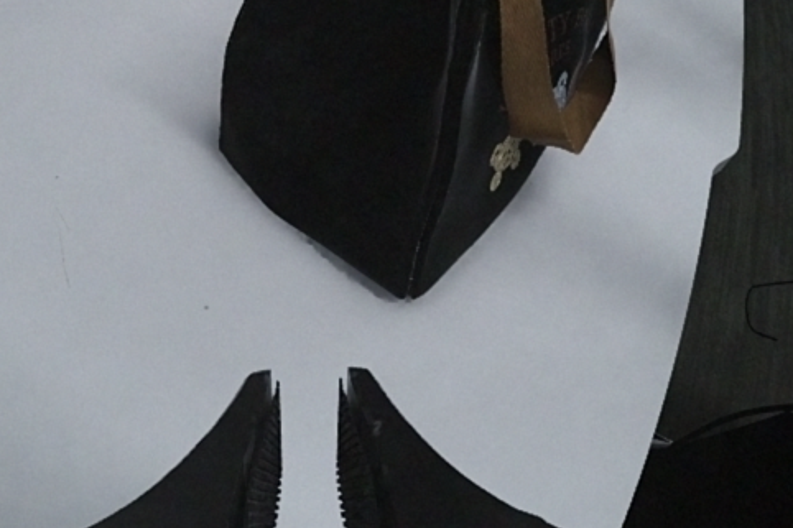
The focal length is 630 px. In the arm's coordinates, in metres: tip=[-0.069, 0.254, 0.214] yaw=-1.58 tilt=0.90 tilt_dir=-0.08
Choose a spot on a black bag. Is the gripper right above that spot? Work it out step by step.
Black bag: at (435, 86)
Going straight down, the gripper lands at: (271, 513)
Error right in the image ≈ 0.065 m
Error up in the image ≈ 0.167 m
Image right, in the arm's axes = (cos(yaw), sin(yaw)) = (cos(-1.58), sin(-1.58)) = (-0.009, -1.000)
Image up, in the arm's axes = (-sin(yaw), cos(yaw)) = (1.000, -0.009)
Move = error right · image right + error up · image up = 0.065 · (-0.009, -1.000) + 0.167 · (1.000, -0.009) = (0.166, -0.067) m
Goal = tip + move = (-0.069, 0.254) + (0.166, -0.067) = (0.097, 0.187) m
Distance to move = √(0.166² + (-0.067)²) = 0.179 m
Lined up (within 0.02 m)? 0.179 ≥ 0.02, so no
